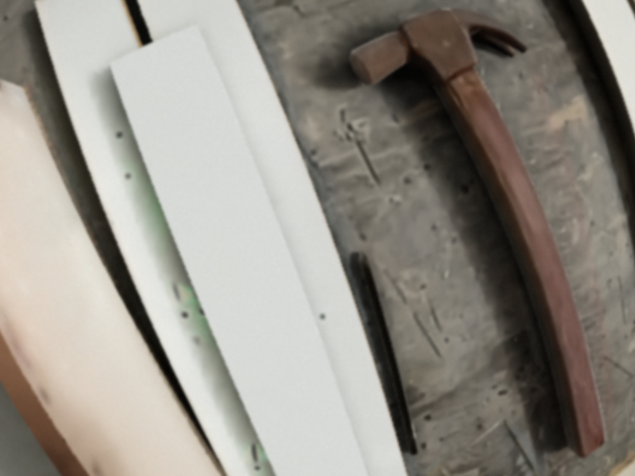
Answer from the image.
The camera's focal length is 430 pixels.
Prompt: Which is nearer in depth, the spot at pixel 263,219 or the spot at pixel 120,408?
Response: the spot at pixel 120,408

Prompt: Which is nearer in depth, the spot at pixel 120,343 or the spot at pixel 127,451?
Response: the spot at pixel 127,451

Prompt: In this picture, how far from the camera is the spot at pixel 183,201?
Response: 244mm

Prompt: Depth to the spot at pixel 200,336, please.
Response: 267mm

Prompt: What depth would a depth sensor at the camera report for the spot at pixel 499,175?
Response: 265mm

